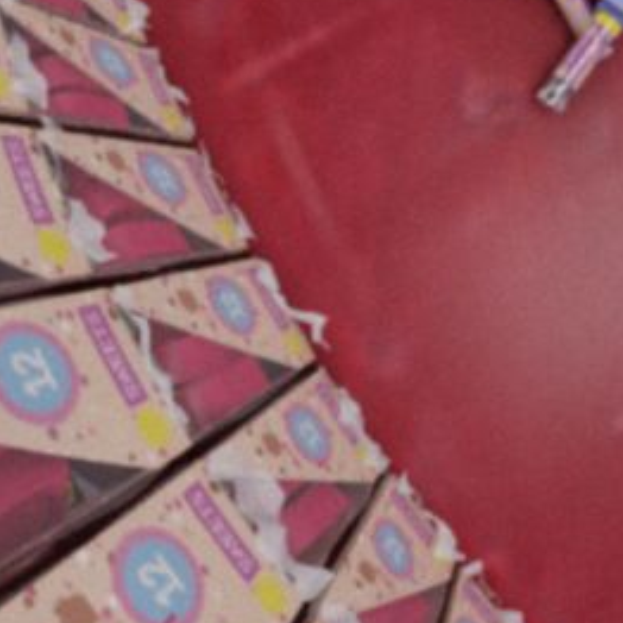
**Question:** is the camera less than 900 millimetres away from point (243,174)
Reply YES or NO.
**Answer:** YES

**Question:** For the log: distance between point (243,174) and point (579,550)?
**Answer:** ~409 millimetres

**Question:** Based on this photo, what's the distance between point (564,500) and point (593,550)?
**Answer:** ~55 millimetres

**Question:** In this picture, how far from the camera is point (369,298)?
**Answer:** ~487 millimetres

